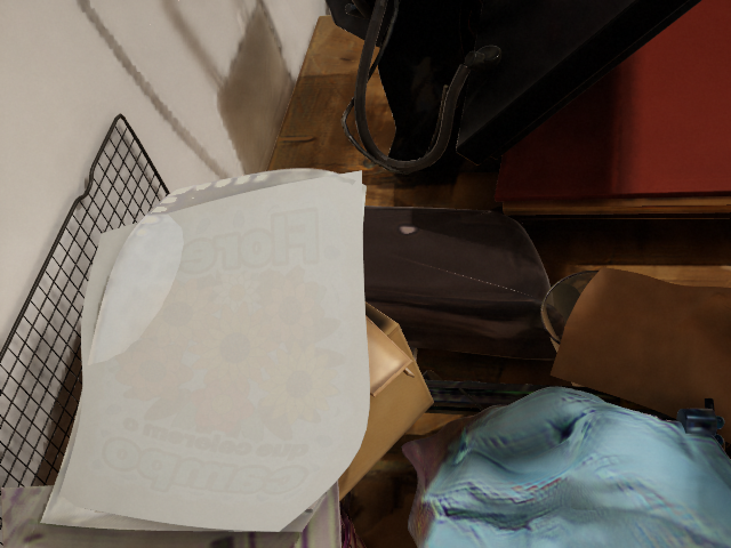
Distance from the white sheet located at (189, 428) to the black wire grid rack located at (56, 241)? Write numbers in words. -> Twenty centimetres
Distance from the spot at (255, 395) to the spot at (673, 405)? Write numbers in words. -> Thirty centimetres
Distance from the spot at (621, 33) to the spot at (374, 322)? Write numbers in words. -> Twenty-seven centimetres
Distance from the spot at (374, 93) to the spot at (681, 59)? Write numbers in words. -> Thirty-five centimetres
